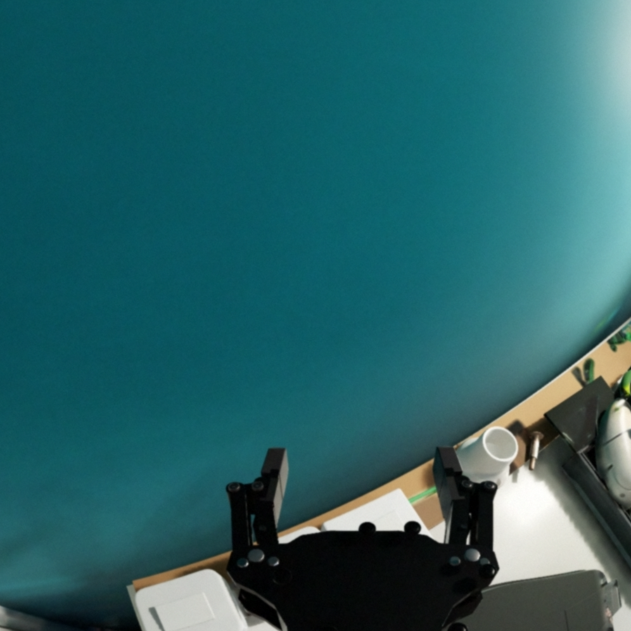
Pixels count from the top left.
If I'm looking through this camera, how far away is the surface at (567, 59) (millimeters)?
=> 137 millimeters
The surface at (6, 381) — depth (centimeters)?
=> 12.0 centimeters
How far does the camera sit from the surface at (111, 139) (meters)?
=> 0.090 meters
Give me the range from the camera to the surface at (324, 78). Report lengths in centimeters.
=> 10.7 centimeters
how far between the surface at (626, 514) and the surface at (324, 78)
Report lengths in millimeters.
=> 463 millimeters
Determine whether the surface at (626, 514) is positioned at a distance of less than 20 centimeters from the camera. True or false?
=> false
